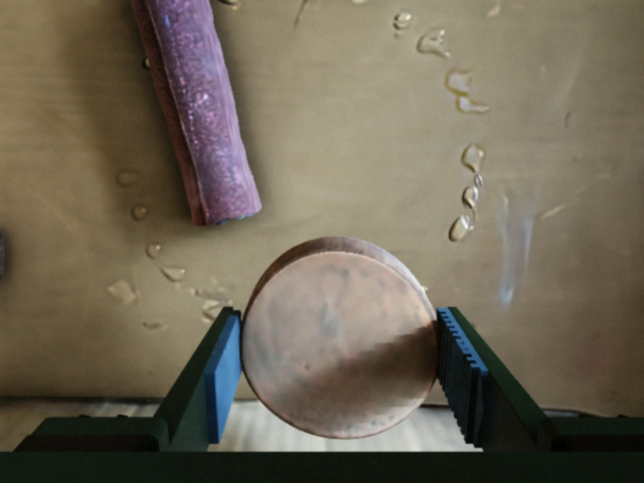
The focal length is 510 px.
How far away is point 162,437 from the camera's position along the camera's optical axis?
0.335 feet

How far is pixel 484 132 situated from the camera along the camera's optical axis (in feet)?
0.82

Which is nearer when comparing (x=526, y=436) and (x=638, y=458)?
(x=638, y=458)

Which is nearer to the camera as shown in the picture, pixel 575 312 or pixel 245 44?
pixel 245 44

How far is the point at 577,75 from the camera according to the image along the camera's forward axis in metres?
0.25

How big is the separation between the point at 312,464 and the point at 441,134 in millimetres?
195

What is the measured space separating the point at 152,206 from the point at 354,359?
0.434 feet

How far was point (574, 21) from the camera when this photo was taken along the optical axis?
0.24m

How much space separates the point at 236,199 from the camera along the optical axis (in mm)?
225

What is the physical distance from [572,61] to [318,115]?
0.12 metres

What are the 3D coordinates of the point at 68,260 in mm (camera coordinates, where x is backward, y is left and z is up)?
(-253, 126, -9)

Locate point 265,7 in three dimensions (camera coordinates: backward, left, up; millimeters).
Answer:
(-237, 26, 109)

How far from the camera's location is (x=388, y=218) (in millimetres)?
255

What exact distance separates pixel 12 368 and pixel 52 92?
141 millimetres

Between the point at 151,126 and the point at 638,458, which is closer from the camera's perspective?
the point at 638,458

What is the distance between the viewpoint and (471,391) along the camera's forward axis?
14.1cm

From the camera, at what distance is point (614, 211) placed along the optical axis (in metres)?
0.26
